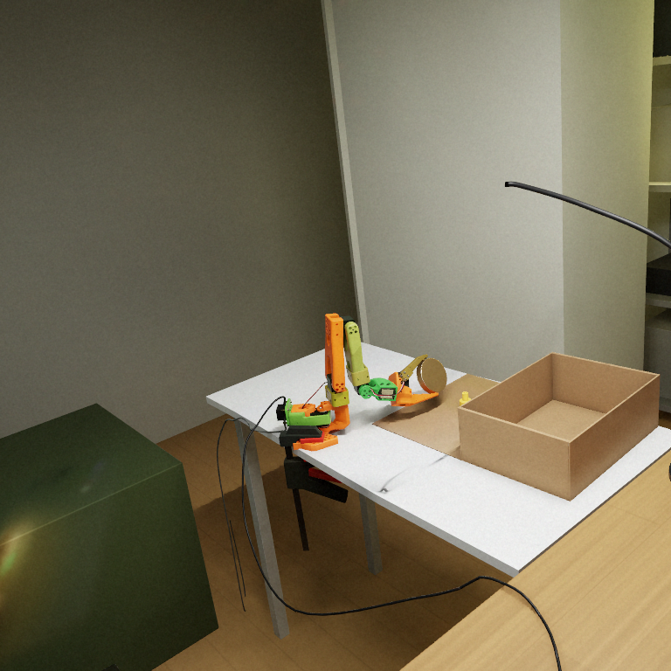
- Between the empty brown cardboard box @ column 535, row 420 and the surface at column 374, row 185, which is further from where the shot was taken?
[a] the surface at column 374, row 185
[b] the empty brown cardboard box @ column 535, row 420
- [a] the surface at column 374, row 185
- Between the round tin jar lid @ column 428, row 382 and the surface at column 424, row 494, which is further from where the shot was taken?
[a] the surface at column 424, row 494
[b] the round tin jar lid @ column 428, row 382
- [b] the round tin jar lid @ column 428, row 382
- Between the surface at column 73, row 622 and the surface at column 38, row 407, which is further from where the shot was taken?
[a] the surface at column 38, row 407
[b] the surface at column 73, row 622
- [a] the surface at column 38, row 407
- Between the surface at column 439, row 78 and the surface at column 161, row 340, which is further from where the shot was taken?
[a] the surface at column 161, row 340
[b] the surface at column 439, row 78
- [a] the surface at column 161, row 340
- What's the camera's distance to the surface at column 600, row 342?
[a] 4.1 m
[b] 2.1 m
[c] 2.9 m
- [b] 2.1 m
